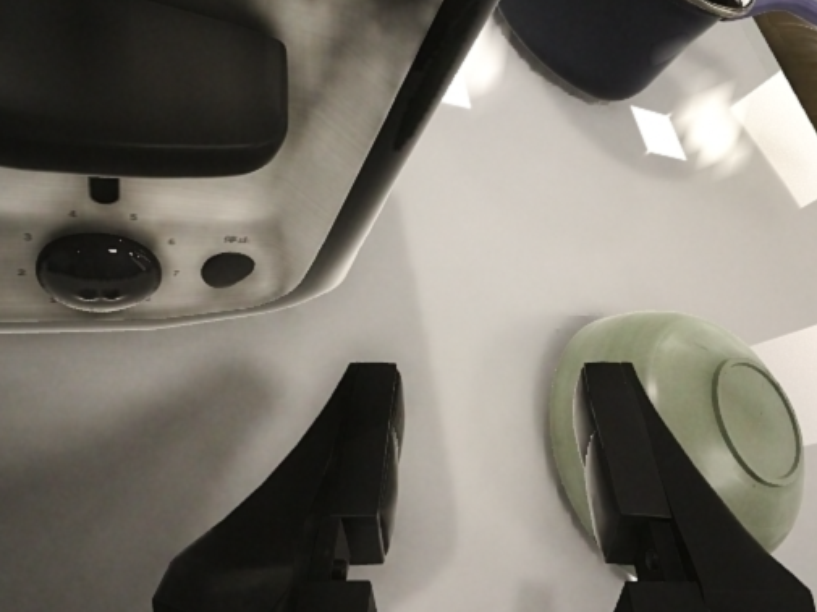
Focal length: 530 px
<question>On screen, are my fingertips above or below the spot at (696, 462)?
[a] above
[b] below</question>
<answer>a</answer>
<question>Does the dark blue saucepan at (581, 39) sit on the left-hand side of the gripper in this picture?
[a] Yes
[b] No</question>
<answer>b</answer>
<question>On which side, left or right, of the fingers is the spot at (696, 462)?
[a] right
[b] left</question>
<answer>a</answer>
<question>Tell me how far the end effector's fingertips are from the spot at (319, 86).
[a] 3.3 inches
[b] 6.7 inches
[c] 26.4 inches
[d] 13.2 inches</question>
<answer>a</answer>
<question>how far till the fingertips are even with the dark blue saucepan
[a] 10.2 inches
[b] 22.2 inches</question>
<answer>a</answer>
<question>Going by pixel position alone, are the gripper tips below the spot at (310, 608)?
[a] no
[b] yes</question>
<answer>a</answer>
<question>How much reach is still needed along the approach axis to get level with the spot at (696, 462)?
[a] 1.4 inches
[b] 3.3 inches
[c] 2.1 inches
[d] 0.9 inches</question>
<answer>d</answer>
